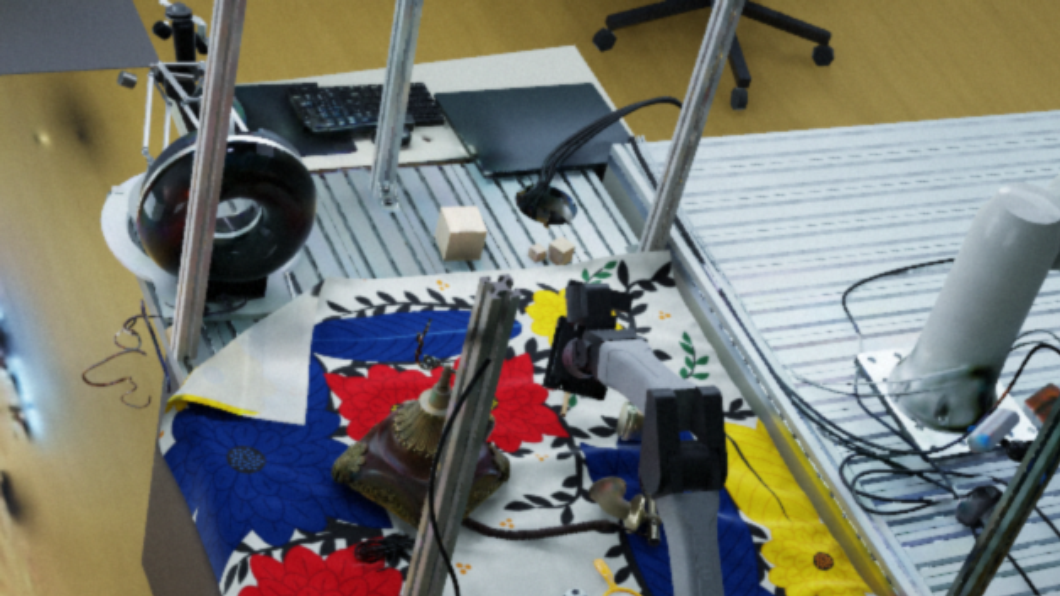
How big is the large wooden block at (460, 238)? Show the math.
Physical size ≈ 7.9 cm
Edges: (459, 207), (462, 259)
Size in the image = sqrt((462 - 459)^2 + (259 - 207)^2) = 52 px
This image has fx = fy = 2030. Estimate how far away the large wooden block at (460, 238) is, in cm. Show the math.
Depth = focal length * physical size / size in the image = 2030 * 7.9 / 52 = 308.4 cm
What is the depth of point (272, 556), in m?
2.57
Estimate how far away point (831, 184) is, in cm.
335.4
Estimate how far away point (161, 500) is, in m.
3.18
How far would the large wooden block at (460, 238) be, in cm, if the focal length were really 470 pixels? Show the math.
Depth = focal length * physical size / size in the image = 470 * 7.9 / 52 = 71.4 cm
